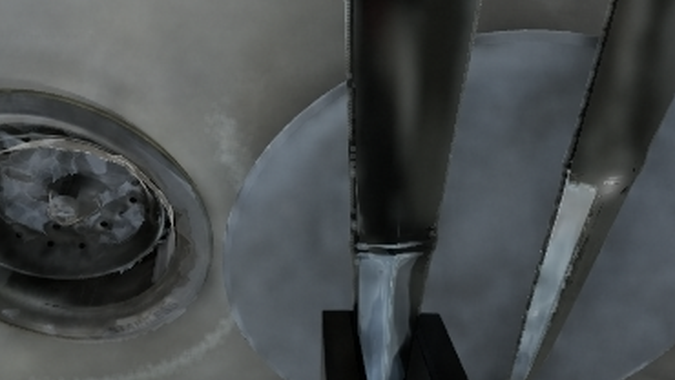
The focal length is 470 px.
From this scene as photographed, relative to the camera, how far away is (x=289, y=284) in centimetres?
15.4

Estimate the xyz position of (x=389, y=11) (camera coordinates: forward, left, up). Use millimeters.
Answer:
(66, -7, 24)

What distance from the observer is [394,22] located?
0.066 metres

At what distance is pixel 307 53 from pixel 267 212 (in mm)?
46

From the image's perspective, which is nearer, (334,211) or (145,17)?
(145,17)

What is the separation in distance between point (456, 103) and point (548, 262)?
6.3 centimetres

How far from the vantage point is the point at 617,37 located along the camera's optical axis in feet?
0.314

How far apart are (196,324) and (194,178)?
0.238 feet

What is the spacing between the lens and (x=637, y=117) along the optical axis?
0.337 ft

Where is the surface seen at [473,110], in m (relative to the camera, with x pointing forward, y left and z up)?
(0.137, -0.038, 0.022)

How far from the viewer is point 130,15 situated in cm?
12.2

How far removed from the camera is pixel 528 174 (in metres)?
0.151

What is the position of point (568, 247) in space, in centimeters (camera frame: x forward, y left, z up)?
(11.6, -5.4, -1.4)

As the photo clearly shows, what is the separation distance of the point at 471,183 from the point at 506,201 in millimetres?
14

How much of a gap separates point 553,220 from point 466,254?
5.7cm

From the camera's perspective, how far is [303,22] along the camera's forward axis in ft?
0.416

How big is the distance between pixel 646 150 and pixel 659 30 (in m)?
0.025

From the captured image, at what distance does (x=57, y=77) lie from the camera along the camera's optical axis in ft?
0.435

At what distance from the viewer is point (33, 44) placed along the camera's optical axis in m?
0.126
